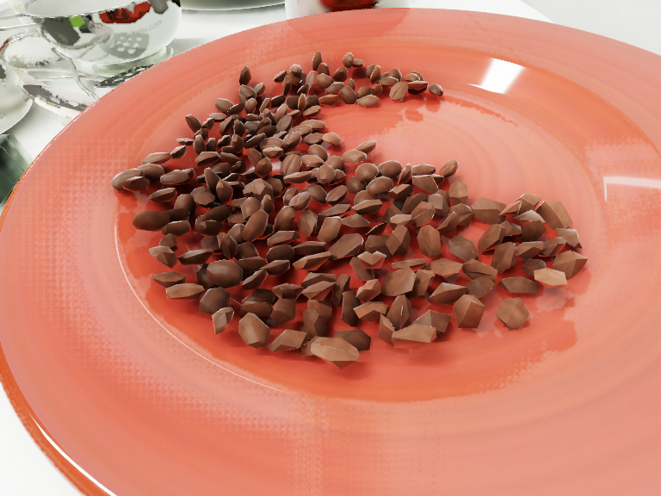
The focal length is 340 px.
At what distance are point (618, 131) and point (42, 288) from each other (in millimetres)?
202

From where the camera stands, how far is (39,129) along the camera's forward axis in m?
0.196

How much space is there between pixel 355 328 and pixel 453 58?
165 millimetres

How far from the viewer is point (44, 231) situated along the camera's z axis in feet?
0.353

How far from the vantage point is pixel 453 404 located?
7.2 cm

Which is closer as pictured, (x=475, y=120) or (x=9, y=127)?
(x=475, y=120)

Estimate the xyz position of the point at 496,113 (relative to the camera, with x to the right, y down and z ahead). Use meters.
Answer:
(0.081, -0.066, 0.168)

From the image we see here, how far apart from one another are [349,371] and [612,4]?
42.3 cm

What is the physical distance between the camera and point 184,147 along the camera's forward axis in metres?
0.143

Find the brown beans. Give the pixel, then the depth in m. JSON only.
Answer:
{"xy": [315, 144], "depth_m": 0.151}

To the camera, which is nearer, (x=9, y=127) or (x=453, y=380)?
(x=453, y=380)

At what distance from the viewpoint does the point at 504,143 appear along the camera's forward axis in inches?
5.92

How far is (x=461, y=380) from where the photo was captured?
7.8 cm

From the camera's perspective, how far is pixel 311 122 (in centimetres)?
16.2

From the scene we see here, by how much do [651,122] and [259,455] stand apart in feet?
0.559

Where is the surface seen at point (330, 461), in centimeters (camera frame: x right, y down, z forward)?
(0.0, 3.9, 6.3)

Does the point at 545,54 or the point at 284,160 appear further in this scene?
the point at 545,54

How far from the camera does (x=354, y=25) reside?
206 mm
